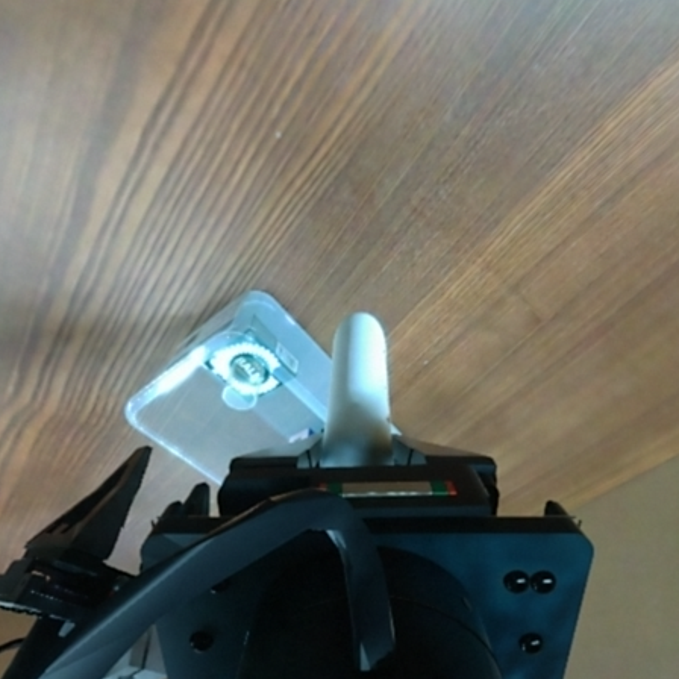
Q: Ranking the white bottle seen at (355, 403) and the point at (469, 264) by distance from the camera, which comes out farther?
A: I think the point at (469, 264).
Q: Ranking the point at (678, 579) and the point at (467, 585) by distance from the camera, which comes out farther?
A: I think the point at (678, 579).
Q: Ranking the point at (38, 125) and the point at (632, 437) by distance from the camera, which comes out farther?
A: I think the point at (632, 437).
Q: distance from camera to the point at (561, 20)?
A: About 0.278 metres.
Q: How far from the white bottle seen at (355, 403) is the point at (469, 264)?
A: They're about 0.236 metres apart.
